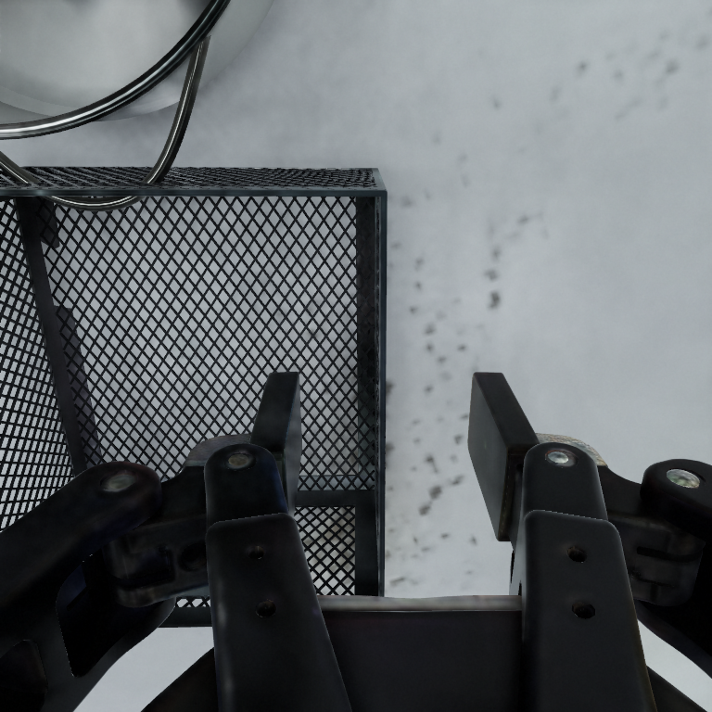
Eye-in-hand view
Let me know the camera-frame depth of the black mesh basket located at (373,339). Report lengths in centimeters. I'd estimate 18.7 centimeters.
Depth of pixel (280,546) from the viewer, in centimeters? The depth is 7.5 centimeters.
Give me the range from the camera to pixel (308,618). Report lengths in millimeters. 64 millimeters or so.
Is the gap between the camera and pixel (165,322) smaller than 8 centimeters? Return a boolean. False
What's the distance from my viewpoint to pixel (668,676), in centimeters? Somewhere near 24.3 centimeters.
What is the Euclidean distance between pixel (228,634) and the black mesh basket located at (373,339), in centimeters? Close to 13.0 centimeters.
